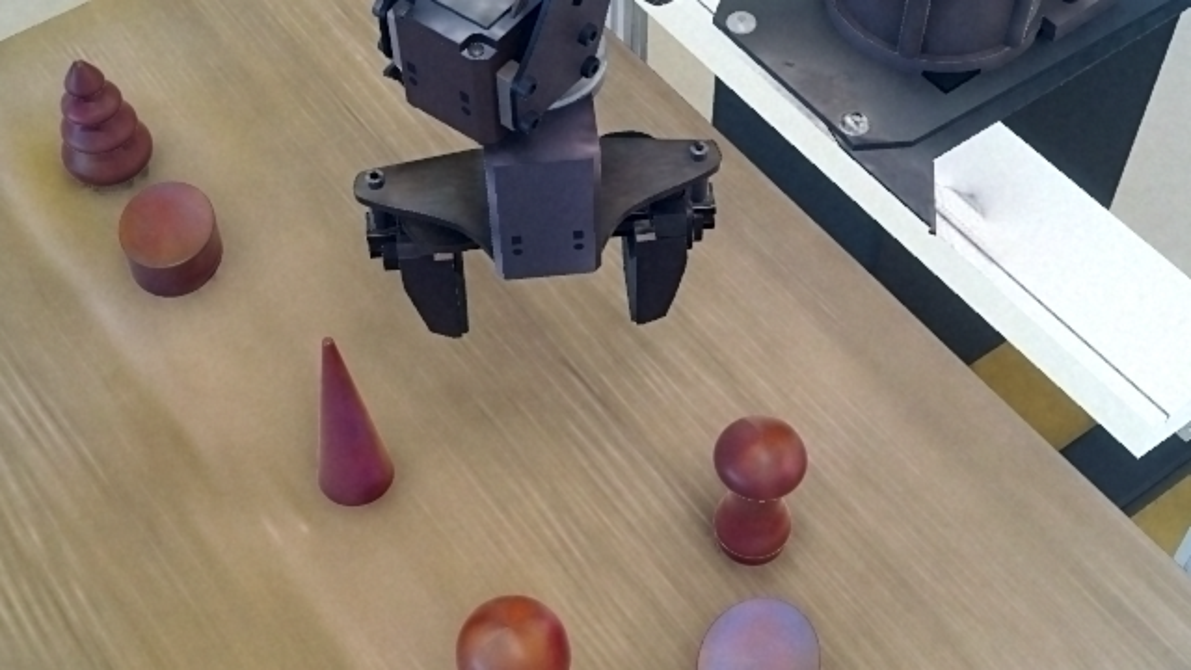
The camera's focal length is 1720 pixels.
the short red cylinder seen at (173, 231) aperture needed	34 millimetres.
est. distance the short red cylinder seen at (173, 231) to the cone seen at (356, 471)	125 millimetres.
depth reading for the cone	553 millimetres.
viewer distance to the short red cylinder seen at (173, 231)	613 millimetres.
